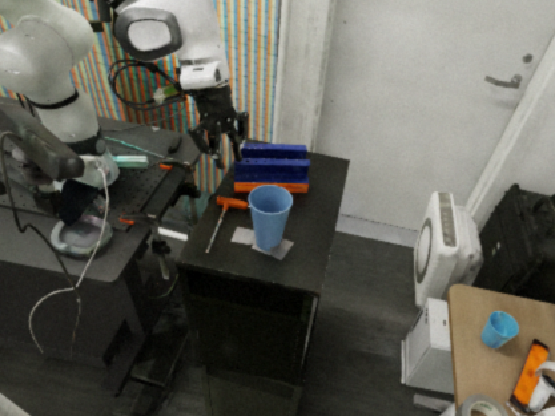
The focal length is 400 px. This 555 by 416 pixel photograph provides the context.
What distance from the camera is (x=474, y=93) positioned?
1724mm

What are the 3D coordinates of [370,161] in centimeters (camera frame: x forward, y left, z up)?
(210.6, -50.8, 24.8)

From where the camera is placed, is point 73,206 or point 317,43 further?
point 317,43

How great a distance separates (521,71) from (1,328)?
2.29 metres

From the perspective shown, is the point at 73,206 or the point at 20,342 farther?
the point at 20,342

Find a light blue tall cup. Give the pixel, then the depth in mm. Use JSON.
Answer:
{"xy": [276, 200], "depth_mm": 888}

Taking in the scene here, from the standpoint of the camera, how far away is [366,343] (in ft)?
5.90

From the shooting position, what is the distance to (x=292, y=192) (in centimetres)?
106.3

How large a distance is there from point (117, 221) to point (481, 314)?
1.03 m

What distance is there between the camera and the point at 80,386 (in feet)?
5.39

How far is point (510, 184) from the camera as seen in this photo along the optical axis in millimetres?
1821

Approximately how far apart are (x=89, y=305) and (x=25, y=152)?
128.3 cm

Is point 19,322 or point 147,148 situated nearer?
point 147,148

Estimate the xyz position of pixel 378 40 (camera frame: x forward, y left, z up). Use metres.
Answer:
(1.704, -0.442, 0.717)

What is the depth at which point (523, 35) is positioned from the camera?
1.52m

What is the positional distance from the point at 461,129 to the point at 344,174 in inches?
40.81

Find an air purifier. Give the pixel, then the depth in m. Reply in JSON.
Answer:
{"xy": [449, 263], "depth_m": 1.650}

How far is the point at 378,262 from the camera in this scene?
7.089 feet

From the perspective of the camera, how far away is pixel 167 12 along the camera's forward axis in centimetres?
74.0
